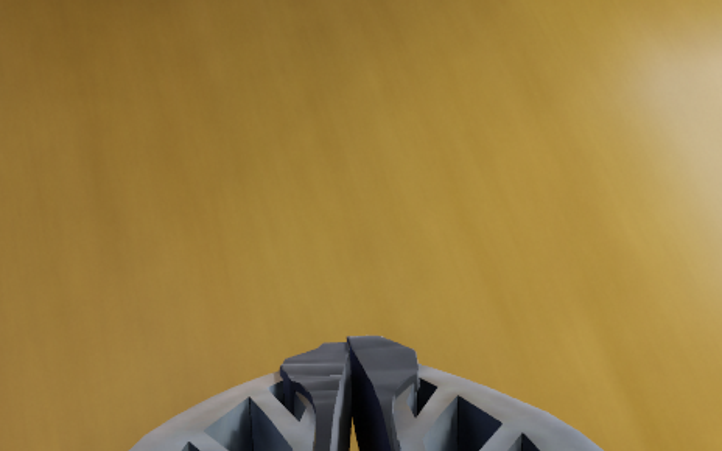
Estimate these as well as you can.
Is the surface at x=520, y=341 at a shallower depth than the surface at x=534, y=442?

No.

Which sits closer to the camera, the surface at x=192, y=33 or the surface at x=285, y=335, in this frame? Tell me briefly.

The surface at x=285, y=335, it seems.

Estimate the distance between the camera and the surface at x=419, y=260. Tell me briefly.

Around 196 mm.

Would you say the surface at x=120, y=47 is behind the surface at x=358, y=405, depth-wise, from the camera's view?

Yes.

